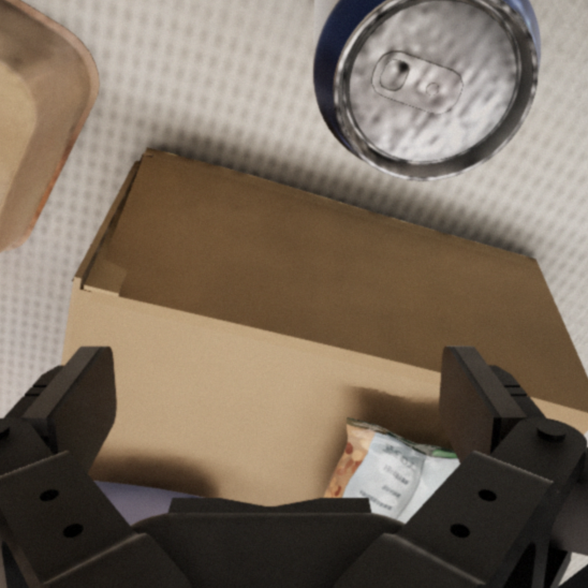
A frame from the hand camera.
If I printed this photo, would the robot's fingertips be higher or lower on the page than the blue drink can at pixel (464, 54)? lower
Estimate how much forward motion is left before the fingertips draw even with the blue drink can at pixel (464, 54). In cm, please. 1.7
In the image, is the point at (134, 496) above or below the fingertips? below
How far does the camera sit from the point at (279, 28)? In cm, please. 29.9
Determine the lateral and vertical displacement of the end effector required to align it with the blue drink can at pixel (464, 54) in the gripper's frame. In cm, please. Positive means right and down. +4.9, -8.3
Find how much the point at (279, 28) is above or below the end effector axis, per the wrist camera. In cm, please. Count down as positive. -10.6
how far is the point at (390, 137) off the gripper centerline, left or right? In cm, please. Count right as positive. +3.2
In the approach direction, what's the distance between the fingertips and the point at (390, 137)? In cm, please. 2.6
